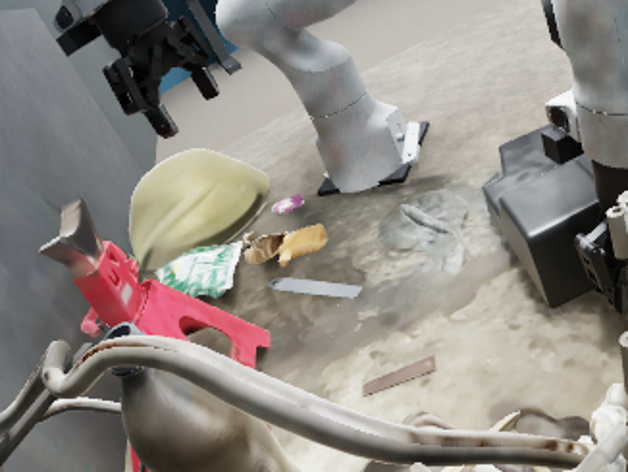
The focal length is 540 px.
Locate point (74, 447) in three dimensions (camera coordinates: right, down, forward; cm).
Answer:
(-25.6, 23.3, 51.1)

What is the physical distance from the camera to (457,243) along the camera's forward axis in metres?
0.679

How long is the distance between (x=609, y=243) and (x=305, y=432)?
389mm

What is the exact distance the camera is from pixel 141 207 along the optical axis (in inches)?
39.67

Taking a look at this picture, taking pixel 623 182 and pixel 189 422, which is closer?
pixel 189 422

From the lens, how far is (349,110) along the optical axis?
0.846 m

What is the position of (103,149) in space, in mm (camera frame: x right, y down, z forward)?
(-497, -211, 1194)

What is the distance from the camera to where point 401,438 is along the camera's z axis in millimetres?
198

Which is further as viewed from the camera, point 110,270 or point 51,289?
point 51,289

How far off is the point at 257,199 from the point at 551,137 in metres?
0.669

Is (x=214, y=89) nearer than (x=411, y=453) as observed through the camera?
No

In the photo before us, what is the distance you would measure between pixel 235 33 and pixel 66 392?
74.1 cm

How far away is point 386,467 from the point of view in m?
0.354

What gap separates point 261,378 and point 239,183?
2.832 ft

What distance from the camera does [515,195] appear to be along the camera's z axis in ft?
1.803

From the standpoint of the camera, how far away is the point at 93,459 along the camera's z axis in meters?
0.534

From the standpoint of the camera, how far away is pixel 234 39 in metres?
0.831
